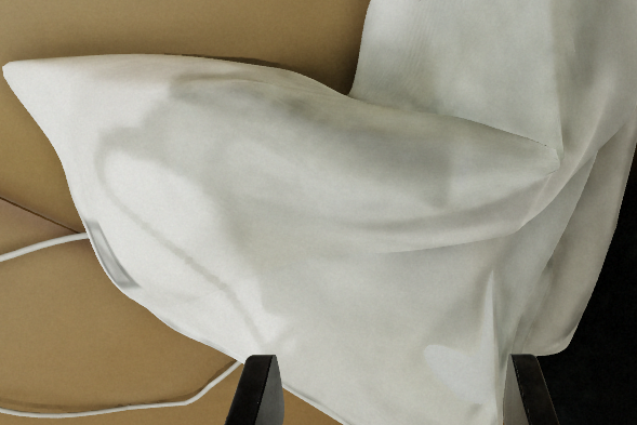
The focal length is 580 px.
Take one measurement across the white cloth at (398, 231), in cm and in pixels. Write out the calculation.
Physical span: about 24.3 cm
Edge pixels: (86, 231), (614, 231)
Span in the image = 614 - 86 = 528 px
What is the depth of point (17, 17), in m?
0.228
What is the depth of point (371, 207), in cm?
15.9
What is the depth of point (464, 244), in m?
0.197
